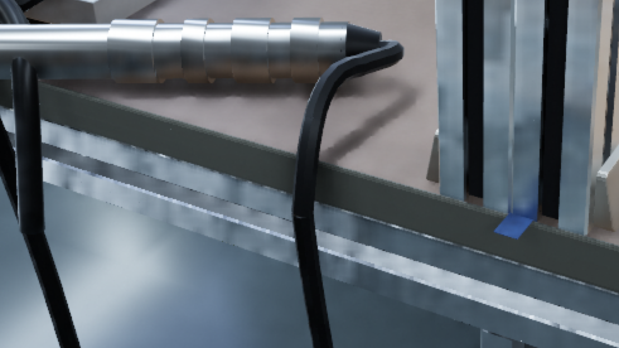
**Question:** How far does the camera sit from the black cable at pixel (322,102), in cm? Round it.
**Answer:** roughly 46 centimeters

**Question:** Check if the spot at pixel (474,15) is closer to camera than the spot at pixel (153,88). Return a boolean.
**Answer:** true

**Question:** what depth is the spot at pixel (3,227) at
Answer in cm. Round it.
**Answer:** roughly 181 centimeters

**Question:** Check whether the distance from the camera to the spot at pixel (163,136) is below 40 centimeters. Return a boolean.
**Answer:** false

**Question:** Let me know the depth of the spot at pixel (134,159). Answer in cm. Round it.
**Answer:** roughly 54 centimeters

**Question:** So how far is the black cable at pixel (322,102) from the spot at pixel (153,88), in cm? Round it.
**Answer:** roughly 10 centimeters

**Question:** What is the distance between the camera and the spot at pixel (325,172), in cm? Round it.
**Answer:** roughly 47 centimeters

